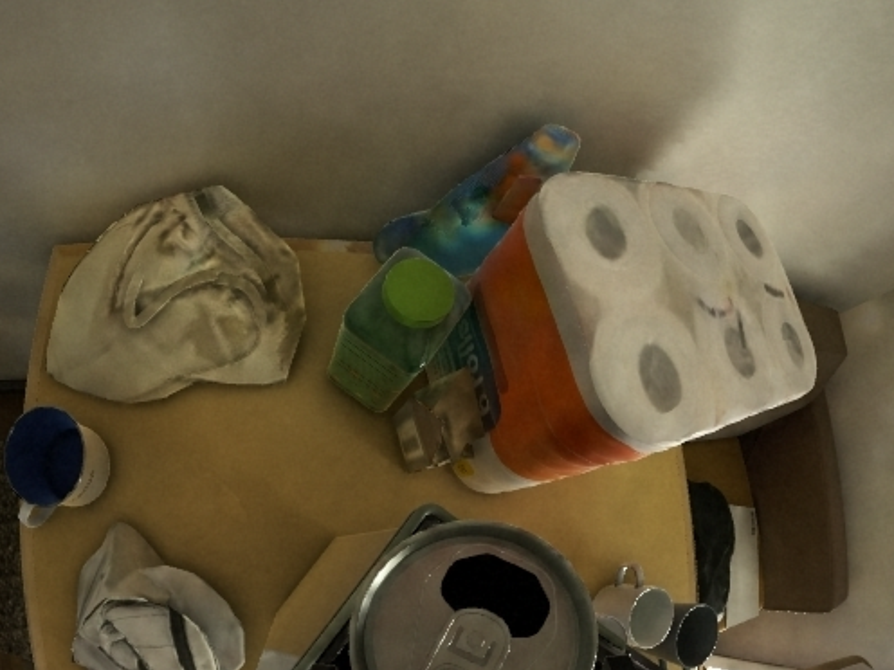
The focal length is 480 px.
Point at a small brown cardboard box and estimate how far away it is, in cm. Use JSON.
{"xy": [428, 424], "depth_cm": 42.5}
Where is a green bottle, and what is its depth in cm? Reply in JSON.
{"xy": [363, 350], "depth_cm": 40.4}
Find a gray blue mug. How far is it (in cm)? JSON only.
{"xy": [680, 651], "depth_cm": 53.4}
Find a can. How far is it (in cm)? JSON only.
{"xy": [437, 622], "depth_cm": 9.6}
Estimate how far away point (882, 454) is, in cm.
81.4
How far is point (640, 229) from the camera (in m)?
0.326
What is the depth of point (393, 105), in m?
0.385
